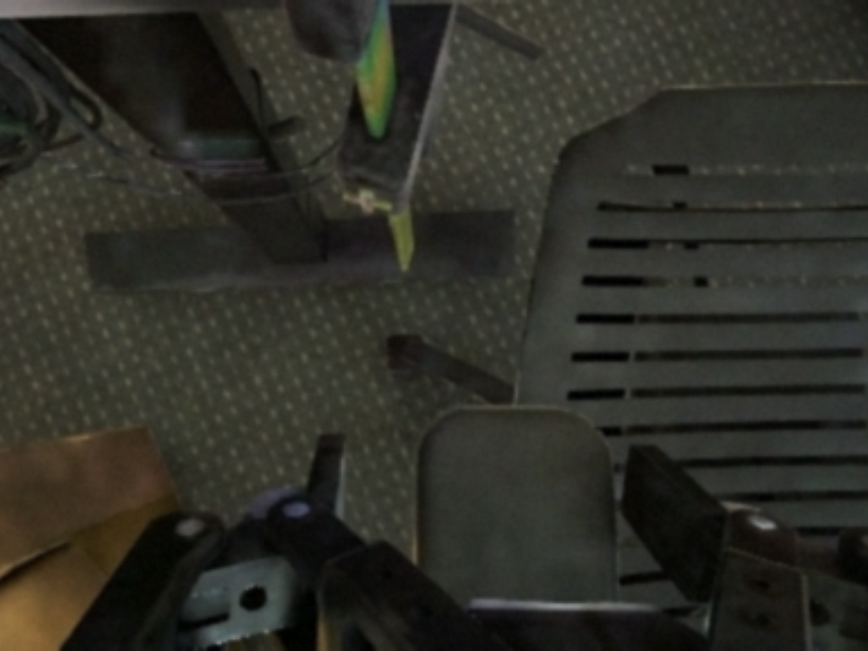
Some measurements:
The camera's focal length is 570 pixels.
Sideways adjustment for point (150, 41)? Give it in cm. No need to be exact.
Left 13 centimeters.

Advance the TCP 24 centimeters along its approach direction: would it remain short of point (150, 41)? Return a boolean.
False

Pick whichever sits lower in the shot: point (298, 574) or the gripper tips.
Point (298, 574).

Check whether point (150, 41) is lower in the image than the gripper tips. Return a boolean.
False.

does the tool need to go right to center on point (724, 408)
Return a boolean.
True

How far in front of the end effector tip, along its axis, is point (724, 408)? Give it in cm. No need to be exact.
22 centimeters.

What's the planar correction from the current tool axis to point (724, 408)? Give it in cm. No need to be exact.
Right 22 centimeters, down 7 centimeters.

